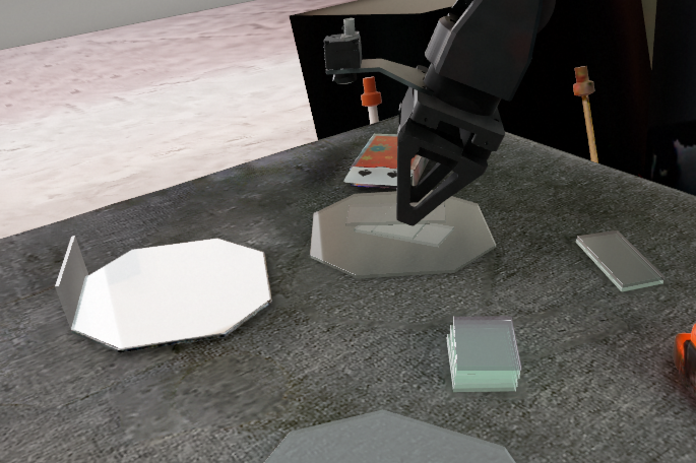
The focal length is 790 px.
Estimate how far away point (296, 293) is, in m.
0.565
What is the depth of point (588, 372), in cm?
46.2
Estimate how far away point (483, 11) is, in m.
0.517
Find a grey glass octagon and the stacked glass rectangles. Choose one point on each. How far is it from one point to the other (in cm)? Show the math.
Grey glass octagon: pixel (329, 222), depth ~ 65.5 cm
Stacked glass rectangles: pixel (499, 353), depth ~ 45.2 cm
Gap in the image plane ~ 11.8 cm
Depth gap = 65.5 - 45.2 = 20.3 cm
Distance = sqrt(gap in the image plane**2 + depth gap**2) = sqrt(11.8**2 + 20.3**2) = 23.5 cm
